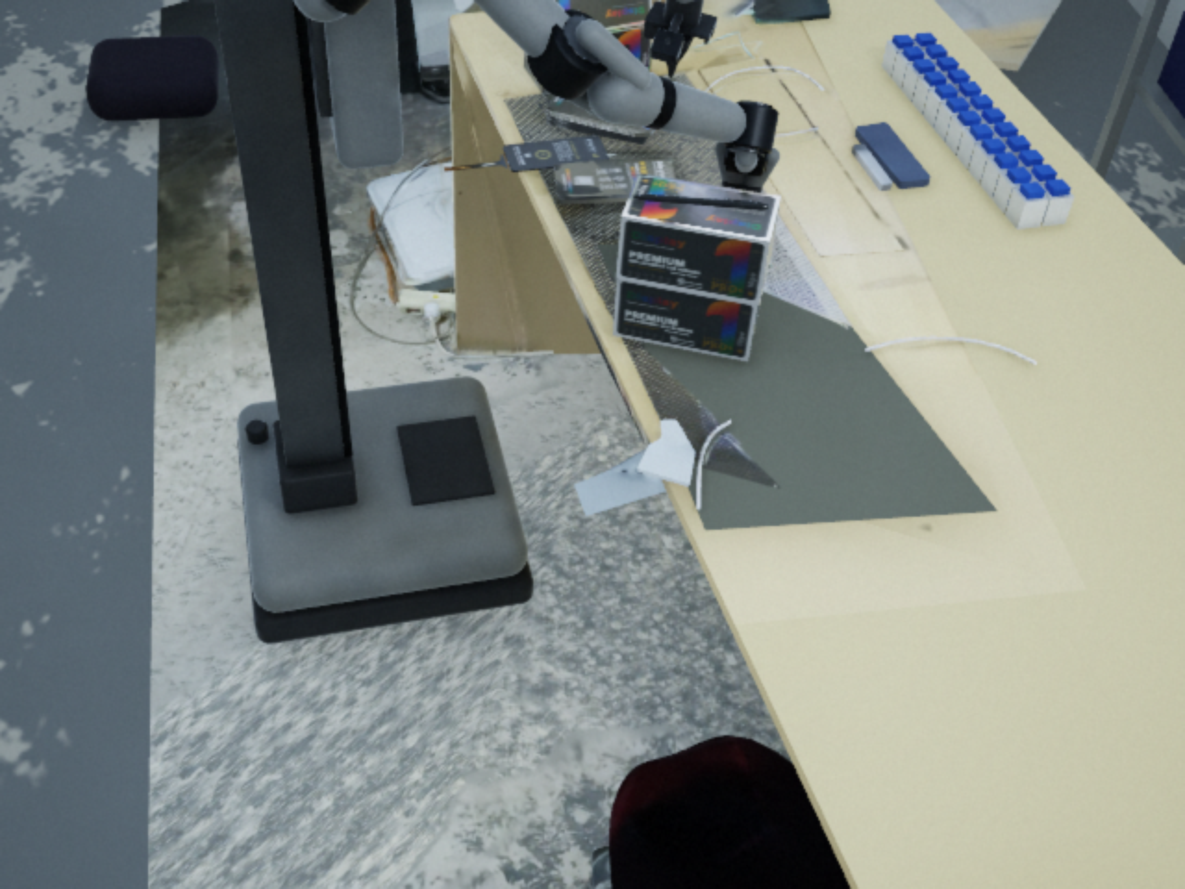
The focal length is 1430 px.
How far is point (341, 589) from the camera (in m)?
2.417
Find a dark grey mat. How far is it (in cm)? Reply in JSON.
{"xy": [845, 447], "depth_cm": 182.4}
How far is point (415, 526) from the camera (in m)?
2.481
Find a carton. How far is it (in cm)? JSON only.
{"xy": [721, 258], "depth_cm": 181.3}
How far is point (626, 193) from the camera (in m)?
2.167
